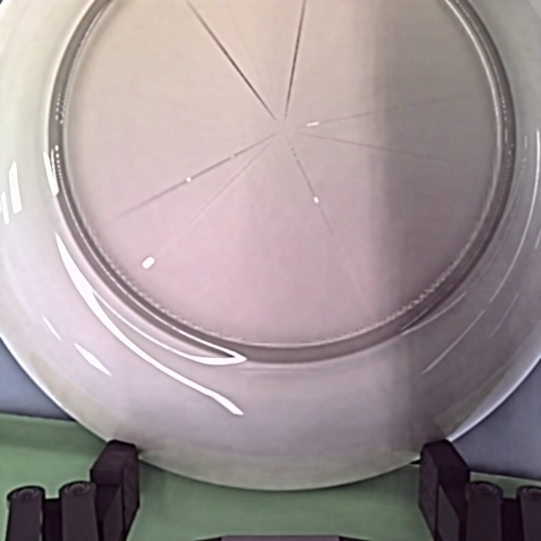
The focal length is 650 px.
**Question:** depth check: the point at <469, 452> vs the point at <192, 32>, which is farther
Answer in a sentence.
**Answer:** Comparing how far the point at <469, 452> and the point at <192, 32> are from the camera, the farther is the point at <469, 452>.

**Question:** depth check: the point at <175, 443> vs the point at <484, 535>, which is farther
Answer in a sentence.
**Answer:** Comparing how far the point at <175, 443> and the point at <484, 535> are from the camera, the farther is the point at <175, 443>.

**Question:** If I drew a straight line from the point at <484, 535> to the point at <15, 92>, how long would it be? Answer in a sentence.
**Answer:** A straight line from the point at <484, 535> to the point at <15, 92> would be 14 cm long.

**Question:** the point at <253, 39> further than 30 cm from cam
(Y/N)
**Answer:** N

